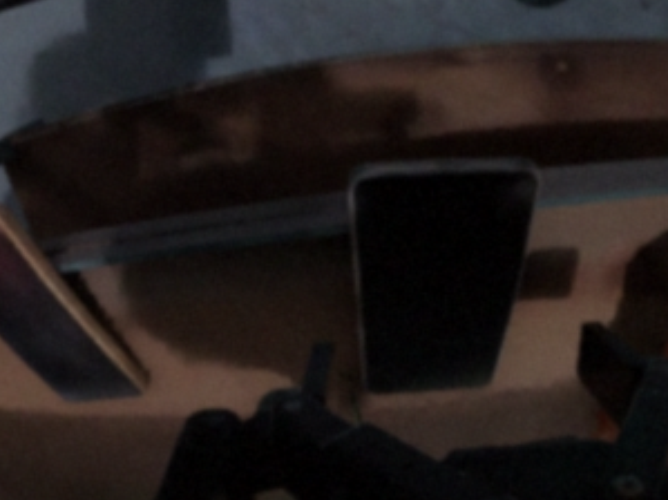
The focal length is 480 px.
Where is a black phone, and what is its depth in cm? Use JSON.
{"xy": [441, 315], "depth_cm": 21.6}
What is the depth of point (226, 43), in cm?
74.3
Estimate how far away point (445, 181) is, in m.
0.169
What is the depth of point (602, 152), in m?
0.708
